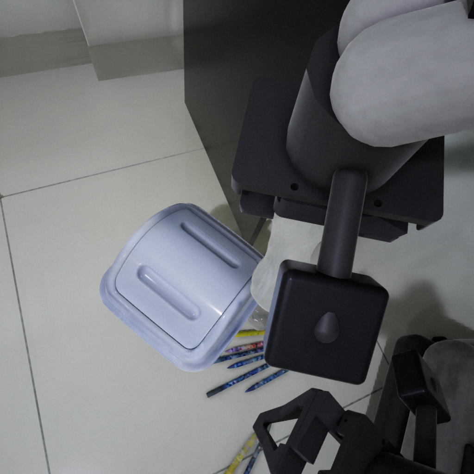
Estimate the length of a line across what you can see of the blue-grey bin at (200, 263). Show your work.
Physical size ≈ 17.1 cm
Edges: (128, 239), (241, 327)
Size in pixels = √((241 - 128)² + (327 - 239)²) = 143 px
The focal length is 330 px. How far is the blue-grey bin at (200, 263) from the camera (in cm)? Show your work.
Distance from the camera = focal length · physical size / size in pixels = 330 · 17.1 / 143 = 39.5 cm
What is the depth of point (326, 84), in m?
0.119
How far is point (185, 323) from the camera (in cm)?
35.7
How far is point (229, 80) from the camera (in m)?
0.492
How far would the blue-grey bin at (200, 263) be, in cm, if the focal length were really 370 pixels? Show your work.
Distance from the camera = focal length · physical size / size in pixels = 370 · 17.1 / 143 = 44.2 cm
